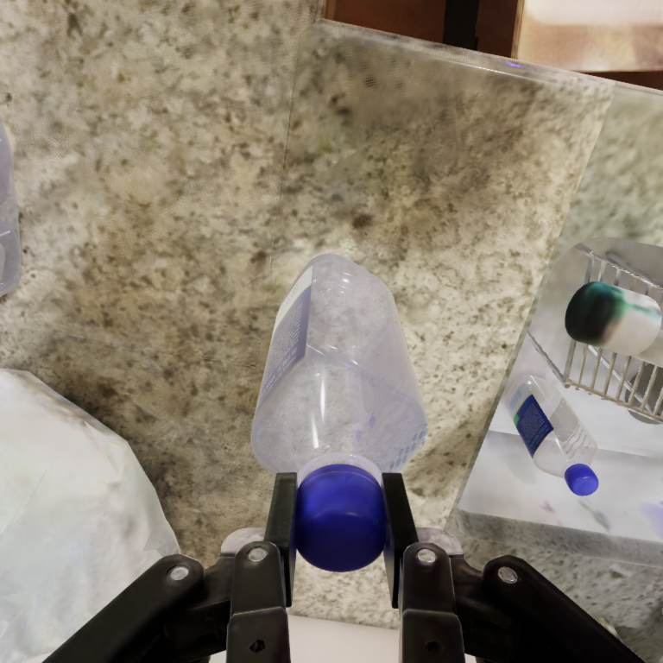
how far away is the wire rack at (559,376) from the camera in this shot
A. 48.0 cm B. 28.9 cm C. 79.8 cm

A

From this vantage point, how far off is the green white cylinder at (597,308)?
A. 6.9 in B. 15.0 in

B

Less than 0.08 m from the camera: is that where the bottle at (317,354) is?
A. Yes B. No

B

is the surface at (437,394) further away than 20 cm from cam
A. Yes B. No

A

